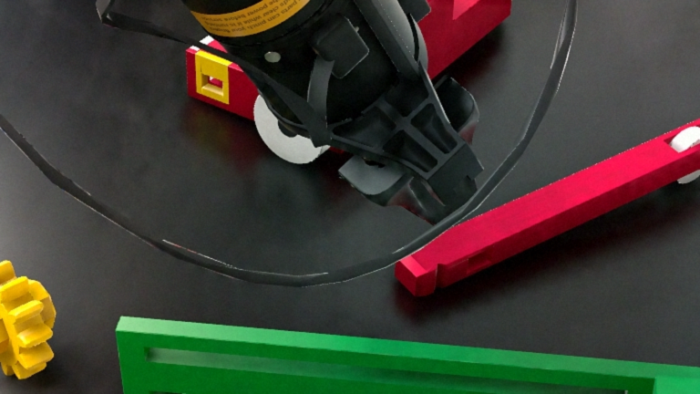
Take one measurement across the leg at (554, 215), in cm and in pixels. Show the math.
Real size ≈ 2.2 cm
Endpoints: (543, 187), (562, 232)
Size in the image = √((562 - 543)² + (232 - 187)²) = 49 px
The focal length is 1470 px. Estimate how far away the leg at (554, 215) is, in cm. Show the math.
Depth = focal length · real size / size in the image = 1470 · 2.2 / 49 = 66.0 cm
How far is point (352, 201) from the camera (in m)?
0.682
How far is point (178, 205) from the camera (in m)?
0.667
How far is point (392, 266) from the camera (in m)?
0.648
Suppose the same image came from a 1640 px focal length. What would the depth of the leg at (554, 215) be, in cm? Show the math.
Depth = focal length · real size / size in the image = 1640 · 2.2 / 49 = 73.6 cm
